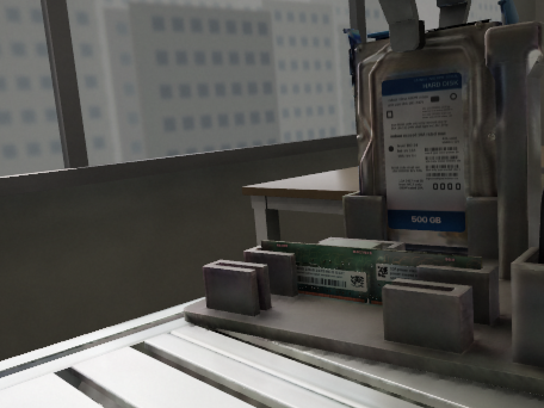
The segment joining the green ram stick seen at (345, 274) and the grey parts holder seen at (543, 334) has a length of 11.8 cm.
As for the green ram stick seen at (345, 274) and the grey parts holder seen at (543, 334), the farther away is the green ram stick.
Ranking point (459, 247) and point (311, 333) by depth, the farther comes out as point (459, 247).
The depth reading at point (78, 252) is 215.2 cm.
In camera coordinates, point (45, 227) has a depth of 206.9 cm.
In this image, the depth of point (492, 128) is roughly 37.8 cm.
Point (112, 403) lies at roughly 26.1 cm from the camera.
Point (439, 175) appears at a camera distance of 40.1 cm.
